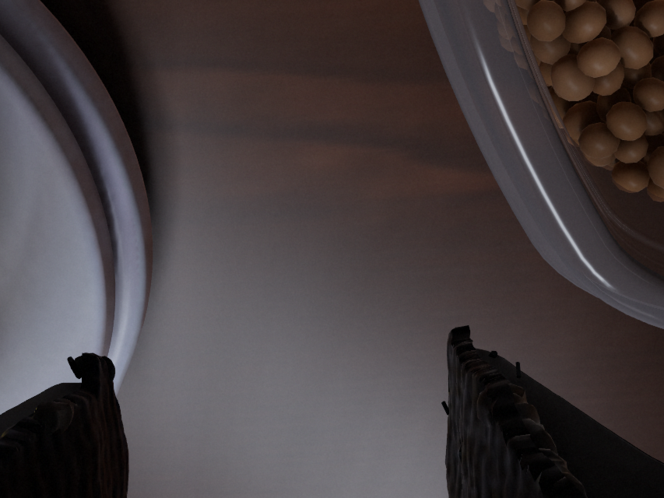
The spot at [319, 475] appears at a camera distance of 23.7 cm.
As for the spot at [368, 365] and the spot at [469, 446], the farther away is the spot at [368, 365].
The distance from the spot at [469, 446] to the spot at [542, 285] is 14.8 cm.
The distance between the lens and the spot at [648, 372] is 22.6 cm.
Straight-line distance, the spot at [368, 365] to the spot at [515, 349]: 3.7 cm.
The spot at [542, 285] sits 21.5 cm from the camera.
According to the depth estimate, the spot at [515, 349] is 22.2 cm from the camera.
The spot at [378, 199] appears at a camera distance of 20.4 cm.
